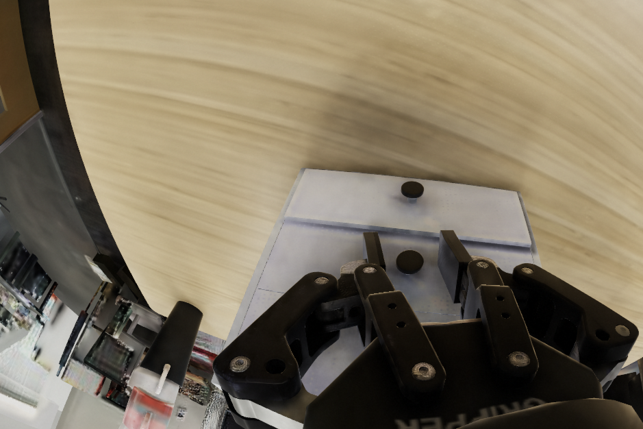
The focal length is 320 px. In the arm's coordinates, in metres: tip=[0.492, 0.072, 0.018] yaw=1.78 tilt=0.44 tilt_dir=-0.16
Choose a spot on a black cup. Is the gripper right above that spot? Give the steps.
Black cup: pixel (177, 325)
Going straight down, the gripper lands at: (412, 198)
Gap right in the image ≈ -0.314 m
Gap up in the image ≈ -0.280 m
Image right, in the arm's axes = (cos(yaw), sin(yaw)) = (cos(1.78), sin(1.78)) = (-0.208, 0.978)
Image up, in the arm's axes = (-sin(yaw), cos(yaw)) = (-0.978, -0.208)
Move = gap right × image right + gap up × image up = -0.314 × (-0.208, 0.978) + (-0.280) × (-0.978, -0.208) = (0.339, -0.249) m
Goal = tip + move = (0.492, 0.072) + (0.339, -0.249) = (0.831, -0.177) m
Distance to move = √(0.339² + (-0.249)²) = 0.421 m
Lined up (within 0.02 m)? 0.421 ≥ 0.02, so no
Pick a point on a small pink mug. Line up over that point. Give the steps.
Small pink mug: pixel (142, 407)
Going straight down, the gripper lands at: (412, 198)
Gap right in the image ≈ -0.311 m
Gap up in the image ≈ -0.274 m
Image right, in the arm's axes = (cos(yaw), sin(yaw)) = (cos(1.78), sin(1.78)) = (-0.208, 0.978)
Image up, in the arm's axes = (-sin(yaw), cos(yaw)) = (-0.978, -0.208)
Move = gap right × image right + gap up × image up = -0.311 × (-0.208, 0.978) + (-0.274) × (-0.978, -0.208) = (0.333, -0.247) m
Goal = tip + move = (0.492, 0.072) + (0.333, -0.247) = (0.825, -0.175) m
Distance to move = √(0.333² + (-0.247)²) = 0.415 m
Already lined up (within 0.02 m)? 0.415 ≥ 0.02, so no
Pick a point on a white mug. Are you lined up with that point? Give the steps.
White mug: pixel (142, 382)
Going straight down, the gripper lands at: (412, 198)
Gap right in the image ≈ -0.327 m
Gap up in the image ≈ -0.273 m
Image right, in the arm's axes = (cos(yaw), sin(yaw)) = (cos(1.78), sin(1.78)) = (-0.208, 0.978)
Image up, in the arm's axes = (-sin(yaw), cos(yaw)) = (-0.978, -0.208)
Move = gap right × image right + gap up × image up = -0.327 × (-0.208, 0.978) + (-0.273) × (-0.978, -0.208) = (0.335, -0.263) m
Goal = tip + move = (0.492, 0.072) + (0.335, -0.263) = (0.827, -0.191) m
Distance to move = √(0.335² + (-0.263)²) = 0.426 m
Lined up (within 0.02 m)? 0.426 ≥ 0.02, so no
